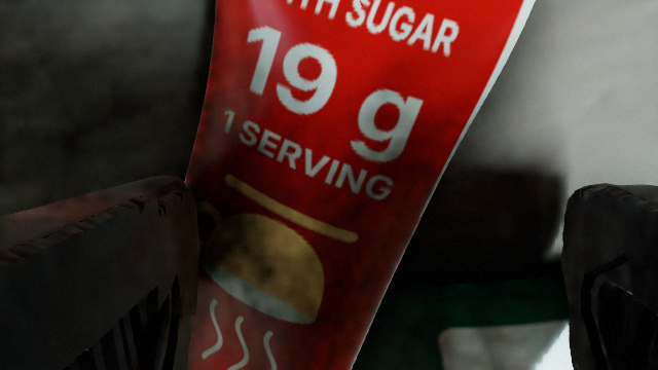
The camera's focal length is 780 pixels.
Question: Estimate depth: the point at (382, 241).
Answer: 8.9 cm

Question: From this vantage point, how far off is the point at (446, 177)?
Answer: 10.0 cm

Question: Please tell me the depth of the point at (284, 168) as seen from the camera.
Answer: 8.7 cm

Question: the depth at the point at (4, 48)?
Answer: 9.5 cm

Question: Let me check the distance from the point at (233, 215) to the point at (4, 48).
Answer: 3.5 cm

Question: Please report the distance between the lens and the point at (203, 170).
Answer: 9.3 cm

